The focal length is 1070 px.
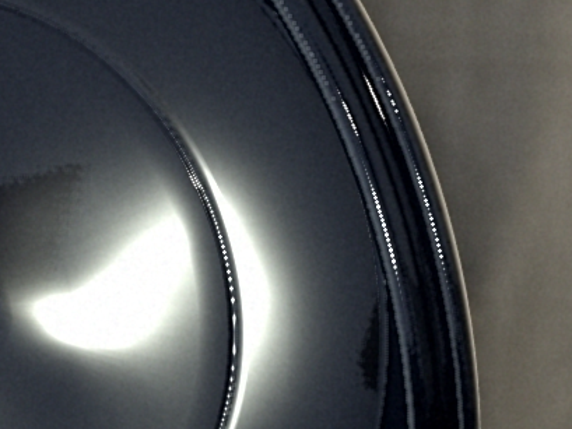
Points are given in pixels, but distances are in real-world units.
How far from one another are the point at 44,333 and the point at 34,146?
0.91 inches

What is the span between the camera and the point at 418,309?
0.259 feet

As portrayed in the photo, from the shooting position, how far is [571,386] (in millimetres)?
120

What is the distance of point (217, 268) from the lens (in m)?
0.126

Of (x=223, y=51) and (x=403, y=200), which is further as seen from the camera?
(x=223, y=51)

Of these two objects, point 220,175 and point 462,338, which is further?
point 220,175

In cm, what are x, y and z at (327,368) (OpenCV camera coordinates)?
(0.5, 1.8, 12.4)

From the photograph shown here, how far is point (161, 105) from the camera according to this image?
125mm

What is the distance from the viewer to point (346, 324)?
12.3cm

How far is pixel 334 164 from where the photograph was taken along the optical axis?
0.395 ft

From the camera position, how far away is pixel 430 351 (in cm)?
7.9

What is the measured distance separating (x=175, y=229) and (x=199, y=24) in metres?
0.024

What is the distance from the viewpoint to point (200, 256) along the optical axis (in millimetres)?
126

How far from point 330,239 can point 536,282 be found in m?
0.024

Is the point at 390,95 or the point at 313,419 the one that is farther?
the point at 313,419

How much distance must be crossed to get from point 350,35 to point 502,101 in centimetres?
4.4

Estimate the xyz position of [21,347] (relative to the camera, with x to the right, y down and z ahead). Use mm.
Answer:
(-33, 17, 133)

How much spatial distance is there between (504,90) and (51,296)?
6.0 centimetres

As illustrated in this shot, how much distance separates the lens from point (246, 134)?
0.402 feet

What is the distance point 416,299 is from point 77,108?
0.063m

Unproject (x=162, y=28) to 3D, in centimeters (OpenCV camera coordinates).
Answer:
(-1.4, -2.2, 12.3)
